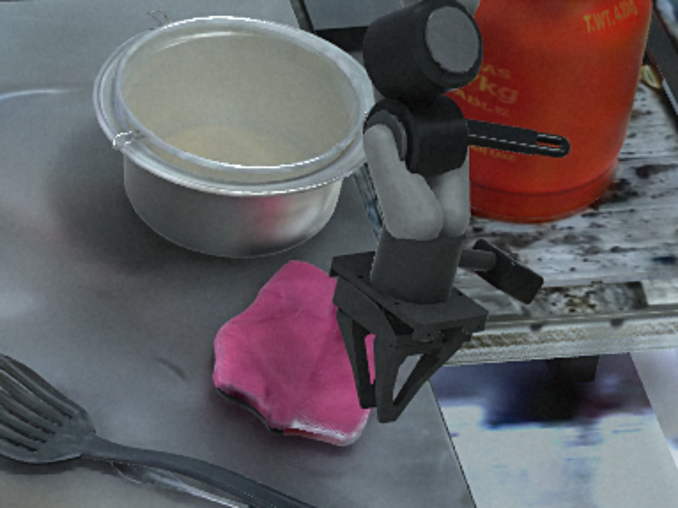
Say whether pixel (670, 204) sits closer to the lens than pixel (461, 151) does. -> no
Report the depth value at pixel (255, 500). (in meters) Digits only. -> 2.4
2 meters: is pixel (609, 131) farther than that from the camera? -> yes
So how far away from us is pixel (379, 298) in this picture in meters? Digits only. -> 2.3
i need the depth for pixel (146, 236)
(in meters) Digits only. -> 2.6
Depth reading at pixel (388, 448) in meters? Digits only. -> 2.5
